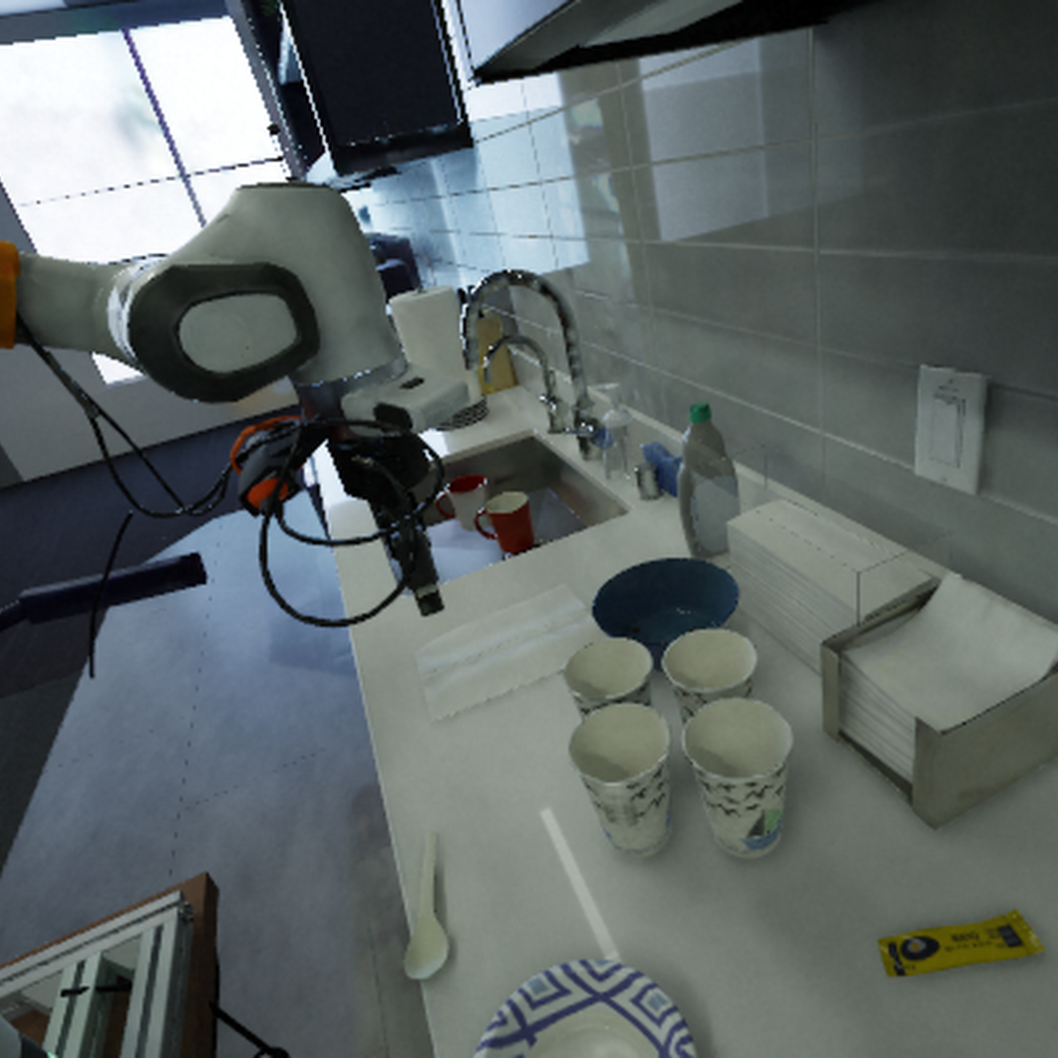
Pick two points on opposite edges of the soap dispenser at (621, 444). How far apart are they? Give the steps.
Physical size ≈ 18.3 cm
Endpoints: (613, 383), (626, 483)
Size in pixels = √((626 − 613)² + (483 − 383)²) = 101 px
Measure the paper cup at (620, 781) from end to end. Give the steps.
Physical size ≈ 12.9 cm
Endpoints: (620, 703), (620, 854)
Size in pixels = 854 − 703 = 151 px
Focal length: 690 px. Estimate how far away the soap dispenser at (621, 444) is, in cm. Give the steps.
Depth = focal length × physical size / size in pixels = 690 × 18.3 / 101 = 125.0 cm
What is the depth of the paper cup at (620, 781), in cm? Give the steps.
Depth = focal length × physical size / size in pixels = 690 × 12.9 / 151 = 58.9 cm
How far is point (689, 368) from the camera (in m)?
1.072
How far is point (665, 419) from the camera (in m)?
1.211
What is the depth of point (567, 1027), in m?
0.496
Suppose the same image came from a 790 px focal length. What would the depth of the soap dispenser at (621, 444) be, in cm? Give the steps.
Depth = focal length × physical size / size in pixels = 790 × 18.3 / 101 = 143.1 cm
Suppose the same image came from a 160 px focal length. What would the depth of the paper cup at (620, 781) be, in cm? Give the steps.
Depth = focal length × physical size / size in pixels = 160 × 12.9 / 151 = 13.7 cm
